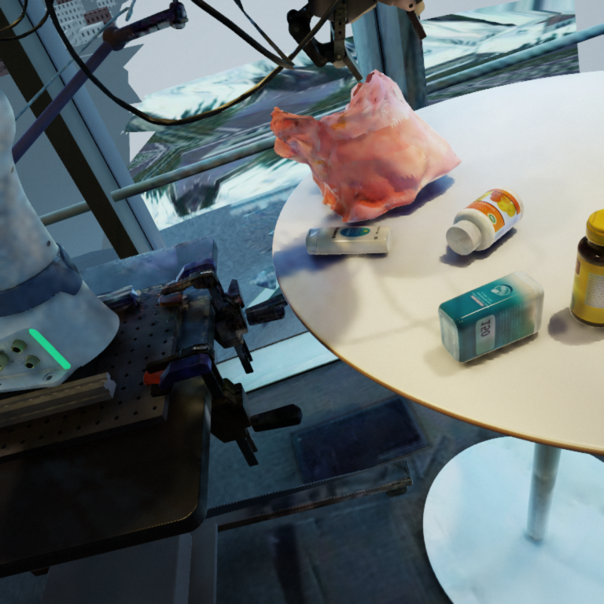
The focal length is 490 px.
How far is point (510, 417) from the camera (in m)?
0.42
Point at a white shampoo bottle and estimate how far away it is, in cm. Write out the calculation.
Pixel: (370, 241)
Opposite edges: (316, 240), (392, 239)
Apparent span = sqrt((392 - 316)^2 + (240 - 239)^2) = 76 px
Actual span: about 10.2 cm
Depth = focal length * actual span / apparent span = 490 * 10.2 / 76 = 65.8 cm
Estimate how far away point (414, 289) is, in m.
0.58
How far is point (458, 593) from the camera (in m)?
1.26
